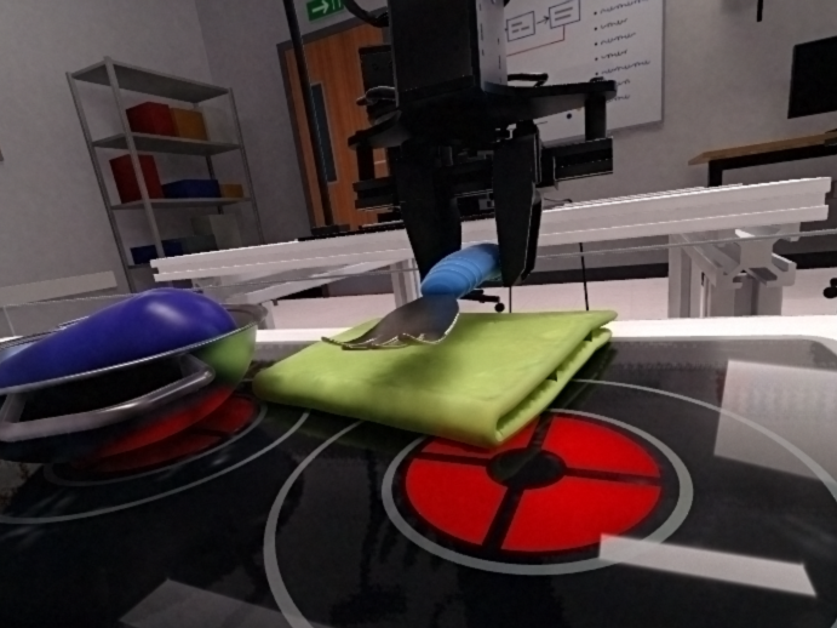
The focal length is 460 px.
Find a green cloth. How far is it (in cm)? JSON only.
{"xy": [504, 377], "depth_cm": 12.1}
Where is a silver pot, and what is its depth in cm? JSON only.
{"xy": [39, 415], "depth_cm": 10.1}
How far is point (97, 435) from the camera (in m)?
0.11
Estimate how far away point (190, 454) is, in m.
0.13
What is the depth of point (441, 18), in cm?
13.7
